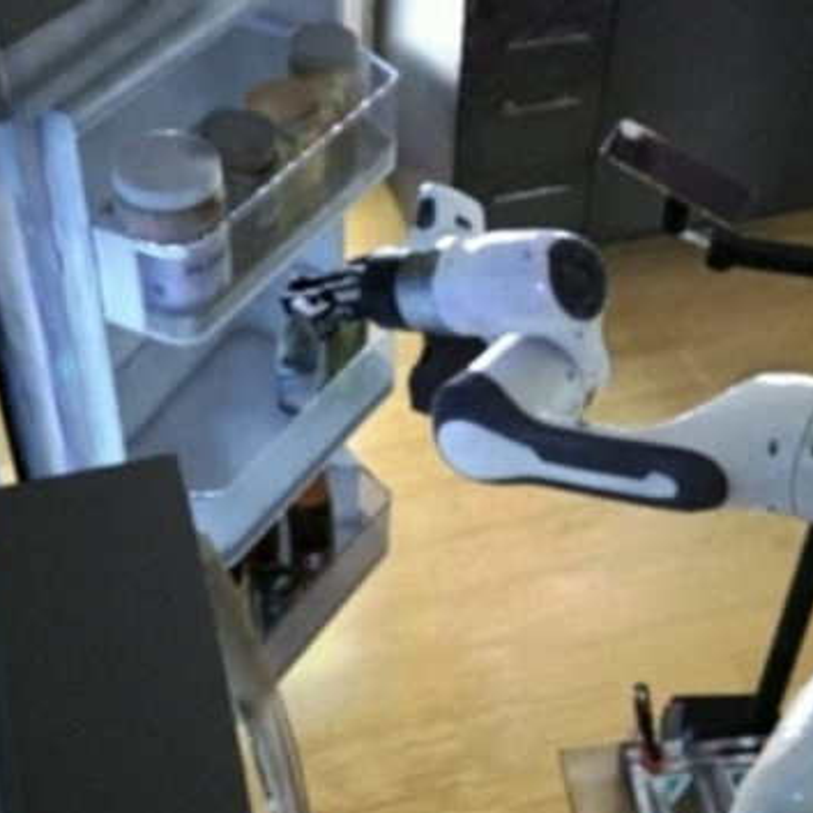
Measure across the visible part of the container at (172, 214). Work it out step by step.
Physical size ≈ 8.4 cm
Edge pixels: (117, 218), (225, 211)
Size in pixels = √((225 - 117)² + (218 - 211)²) = 108 px
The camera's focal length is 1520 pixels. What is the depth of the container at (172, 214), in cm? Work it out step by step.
Depth = focal length · physical size / size in pixels = 1520 · 8.4 / 108 = 118.2 cm
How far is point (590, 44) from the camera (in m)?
3.25
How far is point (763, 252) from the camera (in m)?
1.65
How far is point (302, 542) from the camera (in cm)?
168.8
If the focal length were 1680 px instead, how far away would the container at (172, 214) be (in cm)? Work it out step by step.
Depth = focal length · physical size / size in pixels = 1680 · 8.4 / 108 = 130.7 cm
